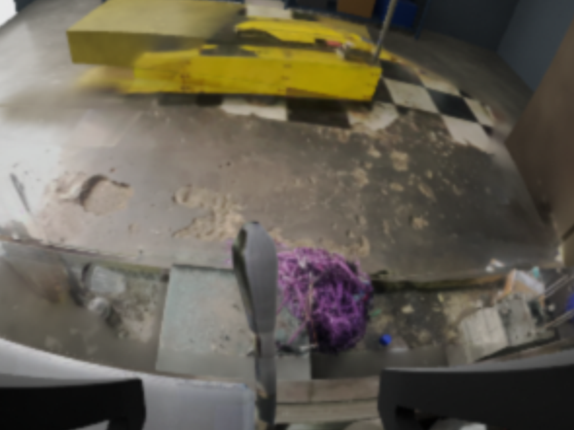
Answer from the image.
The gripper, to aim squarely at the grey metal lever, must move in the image up.
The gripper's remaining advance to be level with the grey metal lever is 0.06 m.
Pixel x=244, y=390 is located 0.04 m from the end effector's fingertips.
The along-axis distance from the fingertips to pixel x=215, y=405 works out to 0.03 m.
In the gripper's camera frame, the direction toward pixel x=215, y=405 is down.
